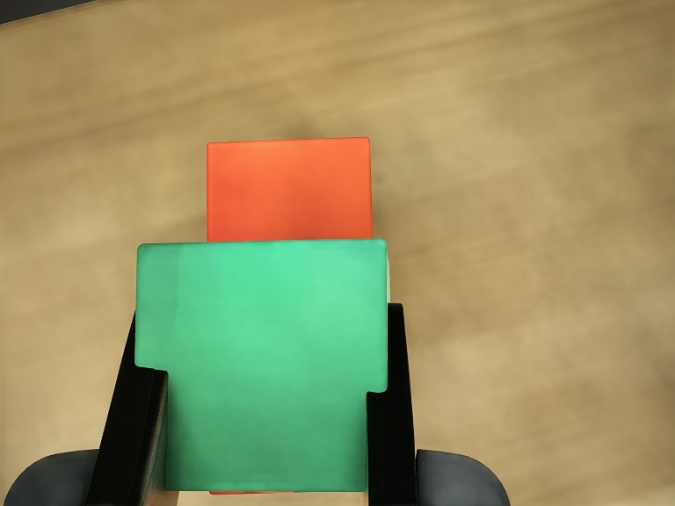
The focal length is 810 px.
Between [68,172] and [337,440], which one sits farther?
[68,172]

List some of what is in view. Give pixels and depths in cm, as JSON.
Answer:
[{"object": "green cube", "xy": [214, 311], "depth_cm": 11.8}]

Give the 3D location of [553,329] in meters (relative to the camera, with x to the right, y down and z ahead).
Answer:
(0.061, 0.022, 0.228)

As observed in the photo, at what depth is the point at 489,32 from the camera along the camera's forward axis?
0.241 metres

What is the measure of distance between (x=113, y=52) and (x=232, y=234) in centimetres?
9.6

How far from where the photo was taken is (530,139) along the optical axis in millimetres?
236

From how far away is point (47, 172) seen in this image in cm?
23.9

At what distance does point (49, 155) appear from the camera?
0.239 metres

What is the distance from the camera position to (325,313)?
116 mm

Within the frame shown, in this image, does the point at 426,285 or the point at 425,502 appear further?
the point at 426,285

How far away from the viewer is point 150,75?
0.242 meters

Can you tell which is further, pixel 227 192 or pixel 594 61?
pixel 594 61

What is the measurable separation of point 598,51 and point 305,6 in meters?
0.088

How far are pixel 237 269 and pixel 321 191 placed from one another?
6.5 cm

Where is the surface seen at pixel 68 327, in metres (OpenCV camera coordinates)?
(-0.077, 0.021, 0.232)

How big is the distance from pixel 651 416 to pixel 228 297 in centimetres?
15.3

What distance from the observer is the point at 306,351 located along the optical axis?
0.381 feet

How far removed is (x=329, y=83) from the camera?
240mm
